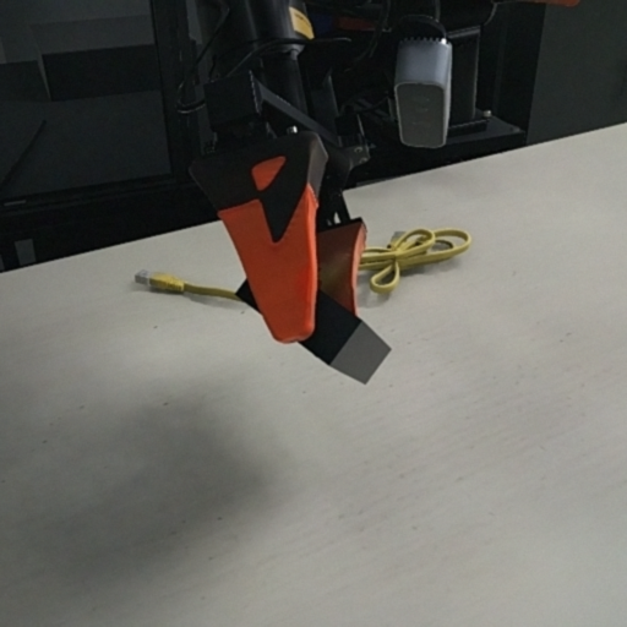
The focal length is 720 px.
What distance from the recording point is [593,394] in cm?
42.9

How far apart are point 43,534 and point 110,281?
0.251 m

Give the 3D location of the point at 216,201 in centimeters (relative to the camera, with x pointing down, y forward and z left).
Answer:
(-4.6, 29.2, 4.0)

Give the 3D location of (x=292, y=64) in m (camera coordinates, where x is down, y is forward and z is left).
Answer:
(-0.119, 0.342, 0.010)

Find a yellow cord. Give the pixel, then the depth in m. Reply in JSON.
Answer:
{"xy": [386, 257], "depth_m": 0.544}

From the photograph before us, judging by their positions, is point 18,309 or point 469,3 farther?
point 469,3

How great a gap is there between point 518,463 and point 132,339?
10.32 inches

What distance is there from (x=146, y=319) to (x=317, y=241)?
0.576 ft

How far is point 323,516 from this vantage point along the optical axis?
35.2 cm

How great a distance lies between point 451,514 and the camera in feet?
1.153

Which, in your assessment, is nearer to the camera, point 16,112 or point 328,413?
point 328,413

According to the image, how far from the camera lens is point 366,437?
0.400 metres

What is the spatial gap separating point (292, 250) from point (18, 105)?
3.034 feet

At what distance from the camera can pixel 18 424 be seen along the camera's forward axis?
41.4 cm

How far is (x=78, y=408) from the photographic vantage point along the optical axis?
1.396ft

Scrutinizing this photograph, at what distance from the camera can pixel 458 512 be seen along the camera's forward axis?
0.353 m

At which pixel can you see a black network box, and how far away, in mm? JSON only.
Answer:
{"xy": [348, 333], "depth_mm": 288}

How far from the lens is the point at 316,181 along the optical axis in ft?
0.971
